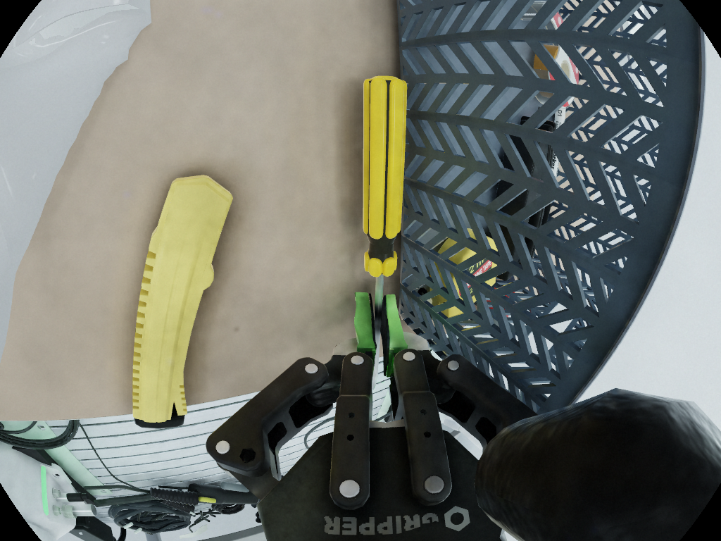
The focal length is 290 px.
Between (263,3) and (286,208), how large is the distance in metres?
0.089

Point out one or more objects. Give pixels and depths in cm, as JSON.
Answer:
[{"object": "blue-grey basket", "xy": [453, 100], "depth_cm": 13.9}]

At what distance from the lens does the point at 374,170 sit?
10.6cm

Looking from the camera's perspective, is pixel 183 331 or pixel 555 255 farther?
pixel 555 255

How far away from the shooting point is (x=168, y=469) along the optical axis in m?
0.315

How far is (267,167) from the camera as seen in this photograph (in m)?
0.108

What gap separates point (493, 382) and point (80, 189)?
177mm

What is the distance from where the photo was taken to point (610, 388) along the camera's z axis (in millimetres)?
1090

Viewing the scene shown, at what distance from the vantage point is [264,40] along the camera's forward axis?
0.081 meters

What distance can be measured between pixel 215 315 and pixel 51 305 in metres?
0.083

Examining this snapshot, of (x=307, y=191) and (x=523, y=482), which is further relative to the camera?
(x=307, y=191)

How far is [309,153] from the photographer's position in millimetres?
115

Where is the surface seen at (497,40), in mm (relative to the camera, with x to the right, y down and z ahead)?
(46, -77, 67)

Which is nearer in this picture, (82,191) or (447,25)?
(82,191)

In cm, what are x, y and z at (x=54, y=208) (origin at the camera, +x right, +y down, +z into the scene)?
(-11.4, -2.3, 6.2)

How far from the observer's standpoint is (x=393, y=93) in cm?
9.0

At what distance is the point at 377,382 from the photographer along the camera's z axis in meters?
0.495

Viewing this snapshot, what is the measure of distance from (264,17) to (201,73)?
0.107ft
